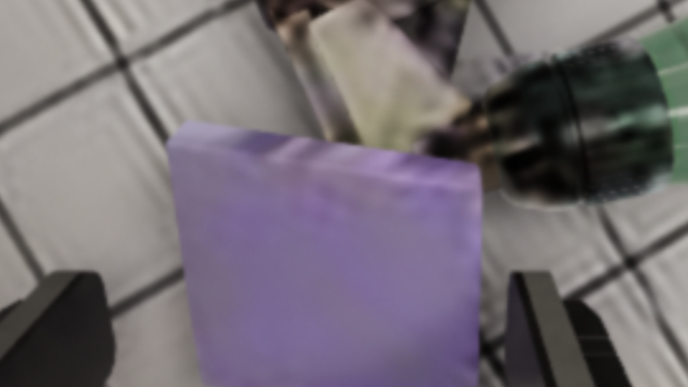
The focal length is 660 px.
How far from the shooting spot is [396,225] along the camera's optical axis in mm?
119

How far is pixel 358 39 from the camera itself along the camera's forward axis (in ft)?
0.43

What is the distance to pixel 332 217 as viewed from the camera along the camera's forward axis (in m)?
0.12

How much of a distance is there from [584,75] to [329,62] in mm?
49

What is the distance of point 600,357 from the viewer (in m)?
0.10

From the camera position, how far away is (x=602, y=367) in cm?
9.5

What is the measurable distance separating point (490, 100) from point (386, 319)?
0.05 meters

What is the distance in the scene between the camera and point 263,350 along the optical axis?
13.6cm

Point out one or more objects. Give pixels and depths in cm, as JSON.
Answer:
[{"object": "purple square block", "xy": [337, 260], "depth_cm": 12.4}]

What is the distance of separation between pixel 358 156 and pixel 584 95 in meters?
0.04

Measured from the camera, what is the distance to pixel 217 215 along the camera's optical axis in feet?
0.40

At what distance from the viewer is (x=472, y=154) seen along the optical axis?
5.08 inches

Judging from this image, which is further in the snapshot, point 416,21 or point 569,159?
point 416,21

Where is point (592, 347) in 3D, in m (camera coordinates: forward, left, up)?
(0.099, -0.038, -0.024)

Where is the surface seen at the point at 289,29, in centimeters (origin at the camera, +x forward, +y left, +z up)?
(13.5, 1.1, 3.3)

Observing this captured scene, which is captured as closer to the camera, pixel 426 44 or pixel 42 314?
pixel 42 314

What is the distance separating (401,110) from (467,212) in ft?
0.09

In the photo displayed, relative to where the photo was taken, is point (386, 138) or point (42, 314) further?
point (386, 138)
